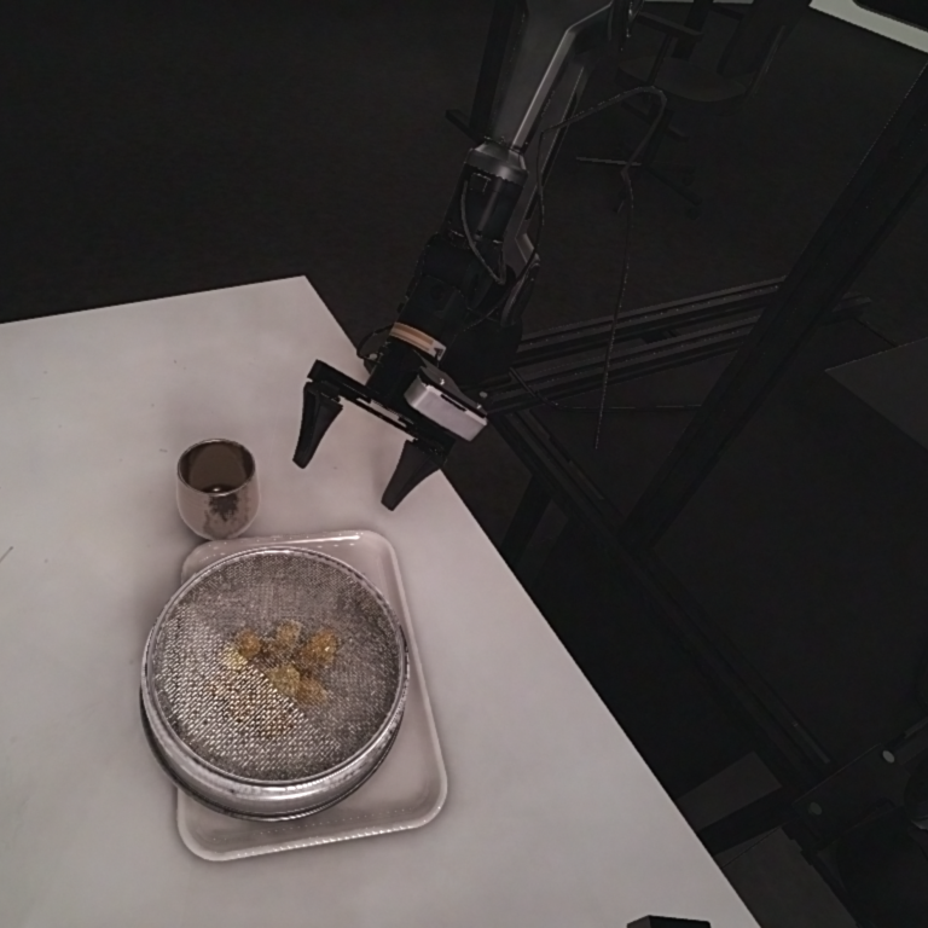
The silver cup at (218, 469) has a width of 7.1cm.
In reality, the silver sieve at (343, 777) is 19.1cm wide.
